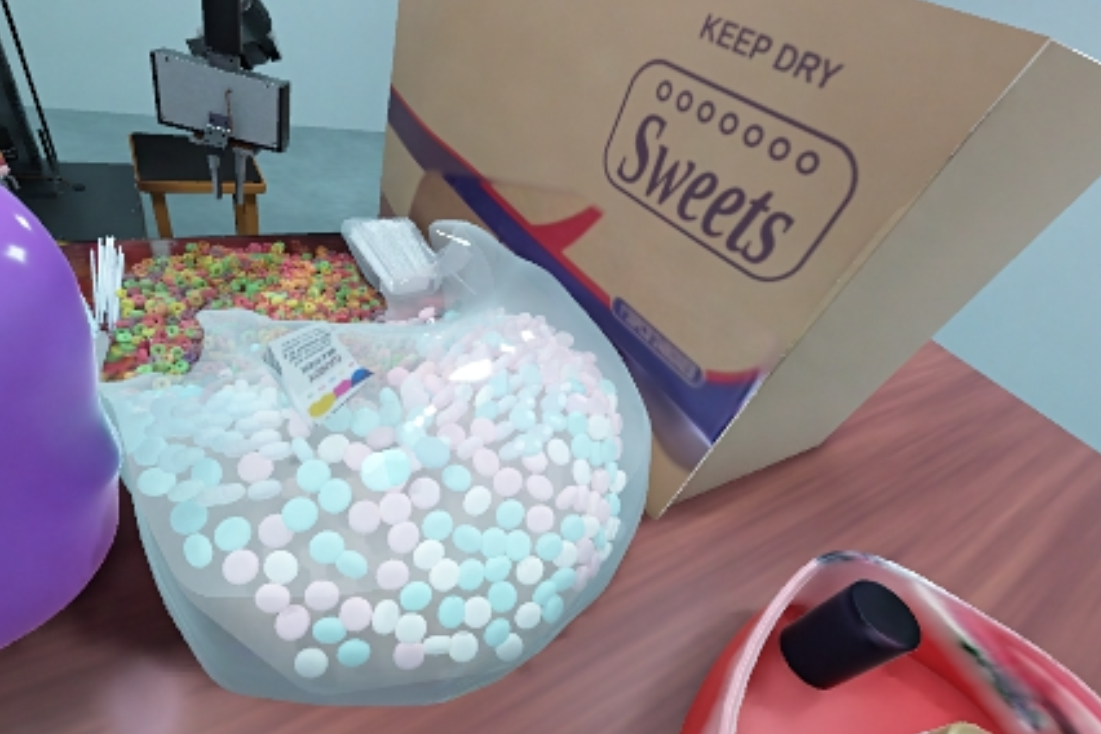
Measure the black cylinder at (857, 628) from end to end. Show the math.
True size ≈ 12.7 cm
Endpoints: (788, 664), (906, 604)
Size in the image = √((906 − 788)² + (664 − 604)²) = 132 px
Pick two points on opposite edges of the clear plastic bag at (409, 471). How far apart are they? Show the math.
True size ≈ 43.2 cm
Endpoints: (147, 557), (640, 396)
Size in the image = √((640 − 147)² + (557 − 396)²) = 519 px
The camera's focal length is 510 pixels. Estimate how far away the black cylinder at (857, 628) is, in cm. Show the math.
Depth = focal length × true size ÷ size in the image = 510 × 12.7 ÷ 132 = 49.1 cm
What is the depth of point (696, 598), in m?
0.574
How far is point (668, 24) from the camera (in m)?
0.482
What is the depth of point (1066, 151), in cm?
44.4
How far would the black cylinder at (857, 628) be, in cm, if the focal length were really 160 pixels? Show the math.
Depth = focal length × true size ÷ size in the image = 160 × 12.7 ÷ 132 = 15.4 cm
